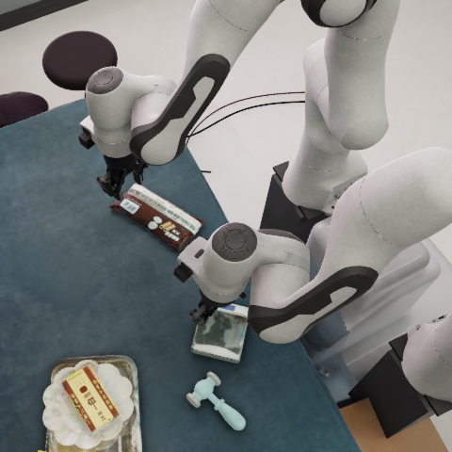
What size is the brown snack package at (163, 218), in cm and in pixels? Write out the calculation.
Real size ≈ 20.1 cm
Edge pixels: (125, 193), (192, 237)
Size in pixels = √((192 - 125)² + (237 - 193)²) = 80 px
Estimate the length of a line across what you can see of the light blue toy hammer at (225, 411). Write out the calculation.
Real size ≈ 12.3 cm
Edge pixels: (197, 383), (242, 428)
Size in pixels = √((242 - 197)² + (428 - 383)²) = 64 px
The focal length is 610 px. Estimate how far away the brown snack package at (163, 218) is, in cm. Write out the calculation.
Depth = focal length × real size / size in pixels = 610 × 20.1 / 80 = 153.3 cm
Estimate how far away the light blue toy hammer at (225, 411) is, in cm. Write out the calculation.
Depth = focal length × real size / size in pixels = 610 × 12.3 / 64 = 117.2 cm
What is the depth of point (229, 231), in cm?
96.4
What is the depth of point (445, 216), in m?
0.718
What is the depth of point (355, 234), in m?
0.798
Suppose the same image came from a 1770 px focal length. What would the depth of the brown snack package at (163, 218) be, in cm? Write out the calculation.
Depth = focal length × real size / size in pixels = 1770 × 20.1 / 80 = 444.7 cm
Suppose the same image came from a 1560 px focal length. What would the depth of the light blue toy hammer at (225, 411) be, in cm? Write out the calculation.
Depth = focal length × real size / size in pixels = 1560 × 12.3 / 64 = 299.8 cm
